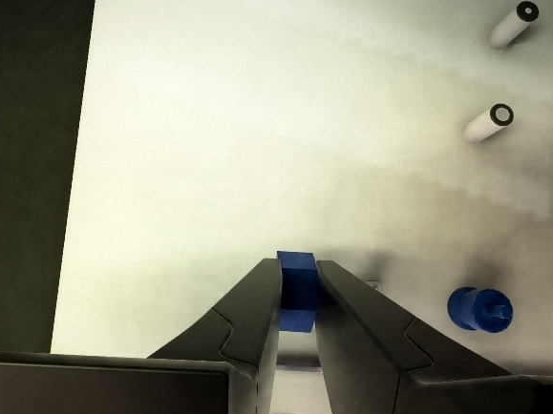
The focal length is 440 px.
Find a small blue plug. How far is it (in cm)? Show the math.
Position in the image: (480, 309)
Edges: (478, 329), (482, 289)
Apparent span = √((482 - 478)² + (329 - 289)²) = 40 px
Actual span ≈ 1.3 cm
Depth = focal length · actual span / apparent span = 440 · 1.3 / 40 = 14.3 cm
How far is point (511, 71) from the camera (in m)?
0.165
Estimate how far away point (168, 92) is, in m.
0.159
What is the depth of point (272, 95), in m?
0.160
